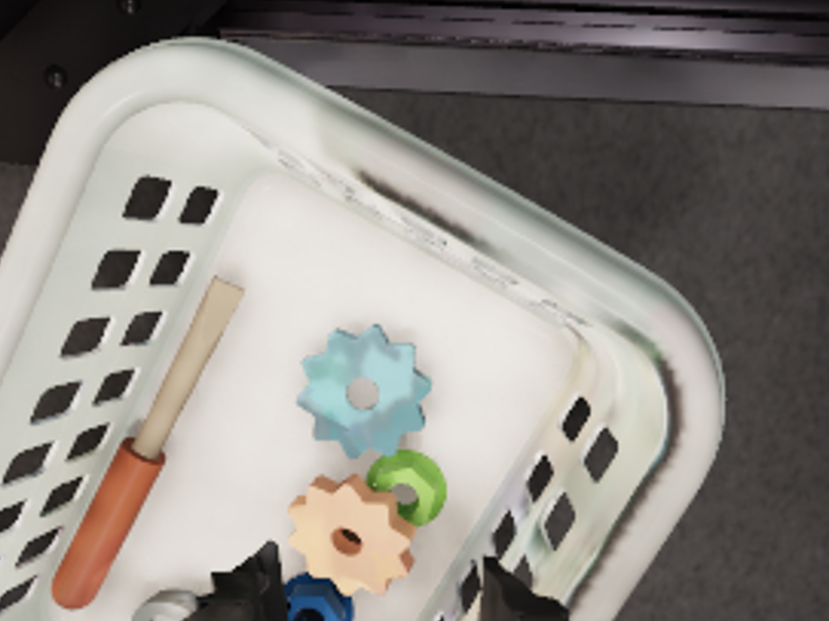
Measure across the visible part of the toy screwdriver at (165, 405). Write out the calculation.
True span ≈ 15.3 cm
Edges: (65, 608), (228, 281)
Span in pixels = √((228 − 65)² + (608 − 281)²) = 365 px
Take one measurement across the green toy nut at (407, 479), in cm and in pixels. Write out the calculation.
True span ≈ 3.2 cm
Edges: (384, 456), (440, 512)
Span in pixels = √((440 − 384)² + (512 − 456)²) = 79 px
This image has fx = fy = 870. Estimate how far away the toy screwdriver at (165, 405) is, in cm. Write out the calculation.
Distance = focal length × true span ÷ span in pixels = 870 × 15.3 ÷ 365 = 36.5 cm
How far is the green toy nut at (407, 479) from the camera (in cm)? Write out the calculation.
Distance = focal length × true span ÷ span in pixels = 870 × 3.2 ÷ 79 = 35.2 cm
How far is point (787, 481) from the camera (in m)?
0.332
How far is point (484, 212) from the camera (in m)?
0.217
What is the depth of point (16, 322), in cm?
24.2
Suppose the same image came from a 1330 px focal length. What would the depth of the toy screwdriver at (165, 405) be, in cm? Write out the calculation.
Distance = focal length × true span ÷ span in pixels = 1330 × 15.3 ÷ 365 = 55.8 cm
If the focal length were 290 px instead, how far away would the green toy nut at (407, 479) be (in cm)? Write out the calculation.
Distance = focal length × true span ÷ span in pixels = 290 × 3.2 ÷ 79 = 11.7 cm
